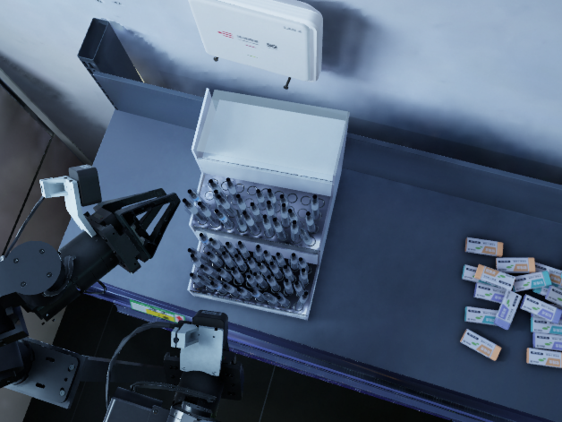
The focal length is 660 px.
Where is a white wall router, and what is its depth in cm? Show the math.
Position in the image: (239, 22)
Edge pixels: (192, 12), (322, 46)
Size in pixels = √((322 − 192)² + (46 − 12)²) = 134 px
Real size ≈ 17.0 cm
Depth = focal length × real size ÷ size in pixels = 660 × 17.0 ÷ 134 = 83.7 cm
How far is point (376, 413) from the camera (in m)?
2.127
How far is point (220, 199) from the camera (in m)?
0.839
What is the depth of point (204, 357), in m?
0.828
